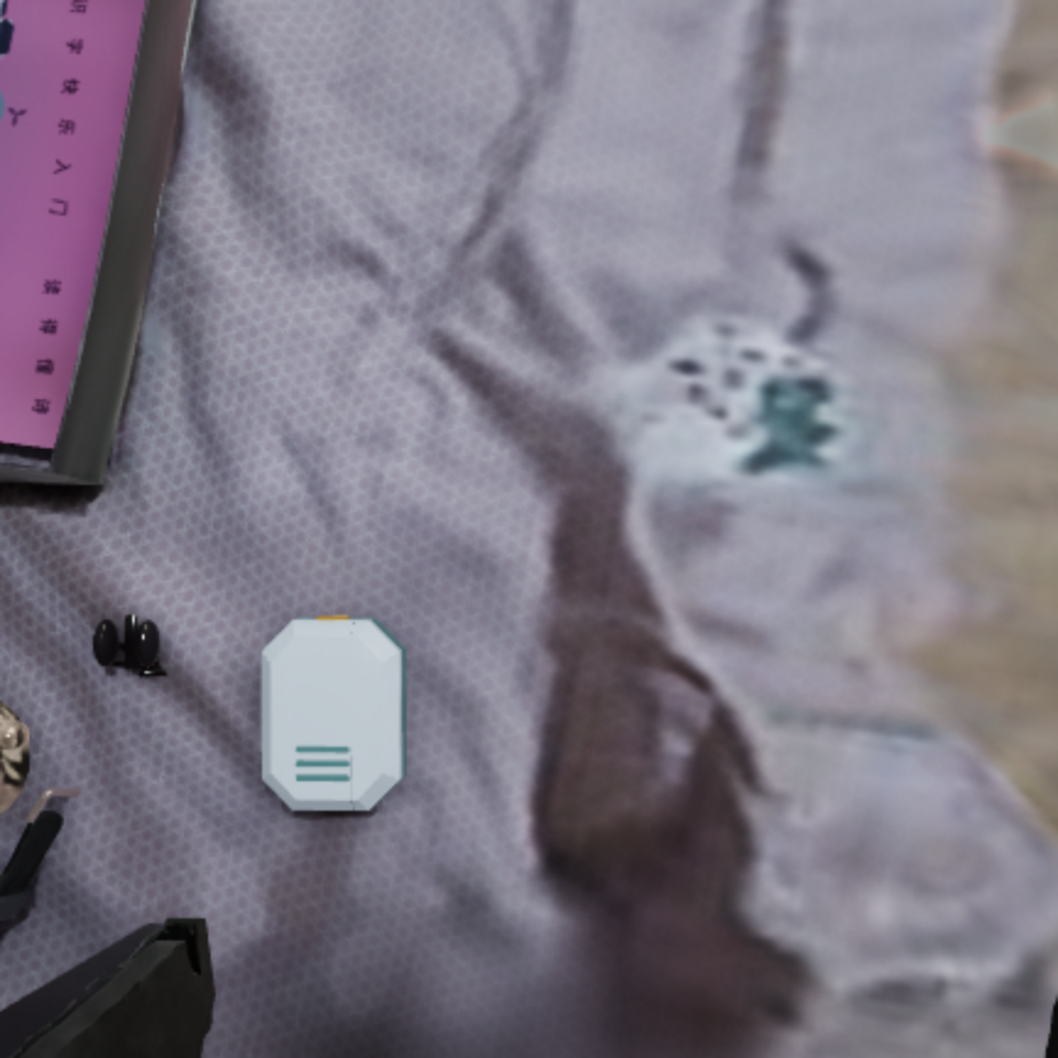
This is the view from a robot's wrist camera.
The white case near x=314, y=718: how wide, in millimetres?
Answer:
45 millimetres
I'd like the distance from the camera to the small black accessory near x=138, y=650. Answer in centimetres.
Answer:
33.9 centimetres
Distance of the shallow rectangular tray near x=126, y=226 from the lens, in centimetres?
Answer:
33.7 centimetres
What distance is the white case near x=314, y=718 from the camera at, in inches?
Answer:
13.2 inches
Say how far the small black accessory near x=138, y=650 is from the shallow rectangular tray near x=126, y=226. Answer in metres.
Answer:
0.135 metres
